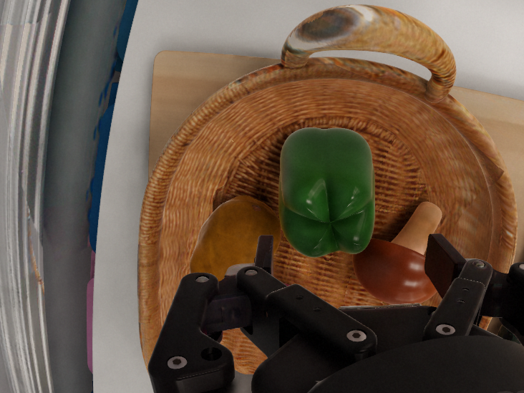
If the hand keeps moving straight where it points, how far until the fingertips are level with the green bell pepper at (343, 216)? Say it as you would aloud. Twenty-eight millimetres.
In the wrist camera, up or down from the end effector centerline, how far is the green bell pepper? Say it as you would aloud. Up six millimetres.
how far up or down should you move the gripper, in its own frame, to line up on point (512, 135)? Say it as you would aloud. Up forty-three millimetres.
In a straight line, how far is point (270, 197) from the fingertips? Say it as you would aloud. One hundred twenty-four millimetres.
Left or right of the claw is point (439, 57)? Right.
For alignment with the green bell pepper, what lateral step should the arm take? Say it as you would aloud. Left one millimetre.
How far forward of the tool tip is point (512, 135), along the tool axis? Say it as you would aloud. One hundred eleven millimetres.
